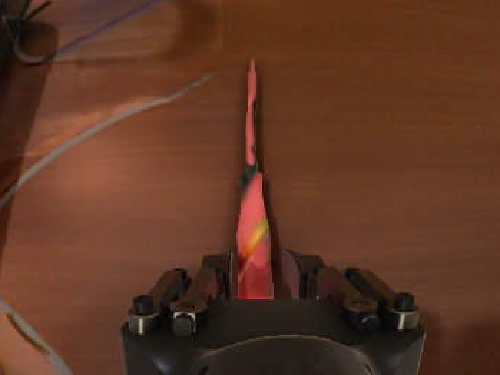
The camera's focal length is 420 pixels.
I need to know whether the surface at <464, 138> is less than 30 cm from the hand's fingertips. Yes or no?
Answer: yes
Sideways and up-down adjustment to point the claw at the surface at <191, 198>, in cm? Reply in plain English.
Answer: For the TCP to aim directly at the surface at <191, 198>, the required in-plane correction is 4.0 cm to the left and 2.8 cm up.
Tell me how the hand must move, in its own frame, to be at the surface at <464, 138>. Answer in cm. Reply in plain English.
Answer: In the end effector's own frame, reaching the surface at <464, 138> takes a move of 14.8 cm to the right, 6.7 cm up and 4.2 cm forward.
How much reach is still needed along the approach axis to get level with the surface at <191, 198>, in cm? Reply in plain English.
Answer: For the fingertips to be even with the surface at <191, 198>, the arm must advance 2.4 cm.
